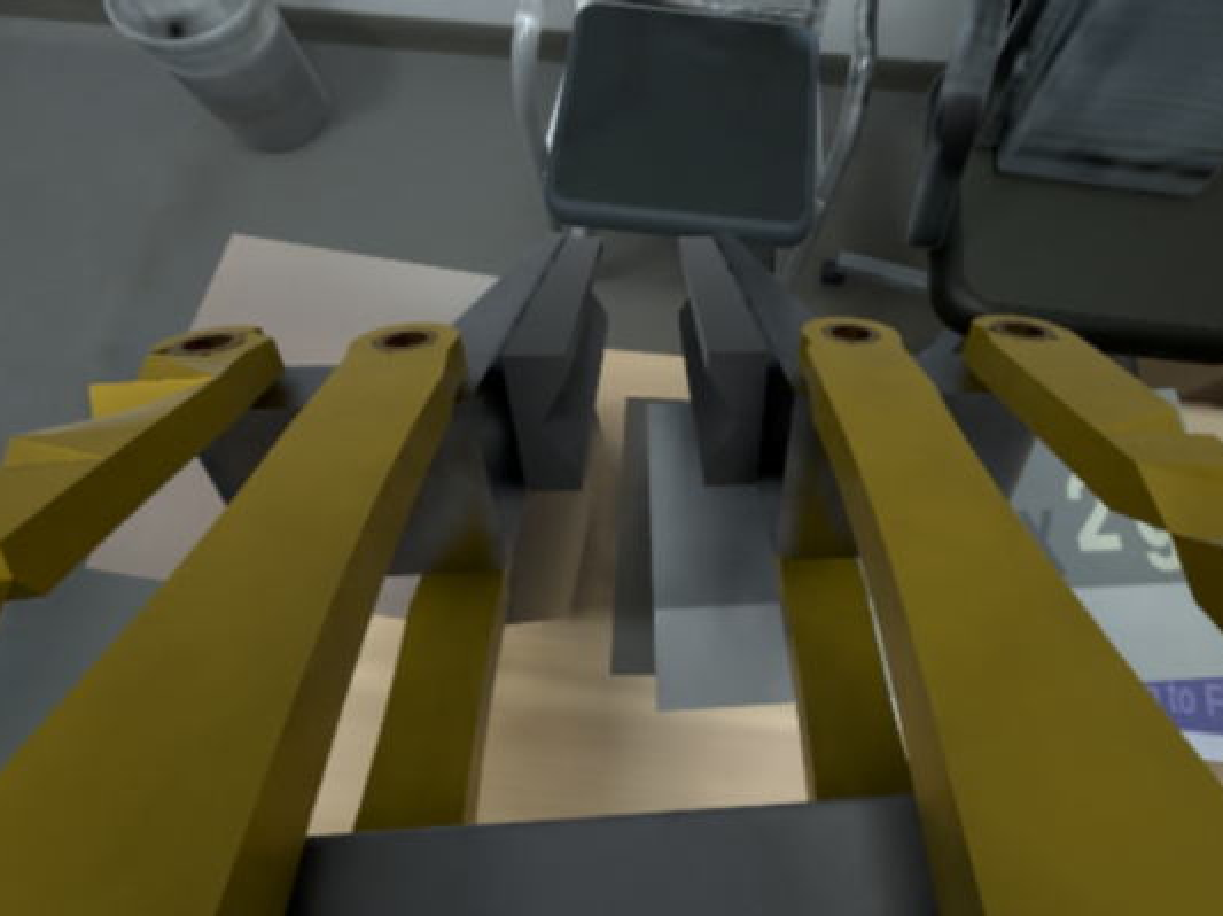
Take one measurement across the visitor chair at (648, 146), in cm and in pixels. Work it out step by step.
Actual size ≈ 49.3 cm
Edges: (526, 146), (855, 146)
Apparent size = 855 − 526 = 329 px
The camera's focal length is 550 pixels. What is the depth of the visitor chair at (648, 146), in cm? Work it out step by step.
Distance from the camera = focal length × actual size / apparent size = 550 × 49.3 / 329 = 82.4 cm
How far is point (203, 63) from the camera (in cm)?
101.7
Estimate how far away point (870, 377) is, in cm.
4.7
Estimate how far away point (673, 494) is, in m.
0.125
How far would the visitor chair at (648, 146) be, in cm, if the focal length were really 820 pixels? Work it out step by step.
Distance from the camera = focal length × actual size / apparent size = 820 × 49.3 / 329 = 122.9 cm
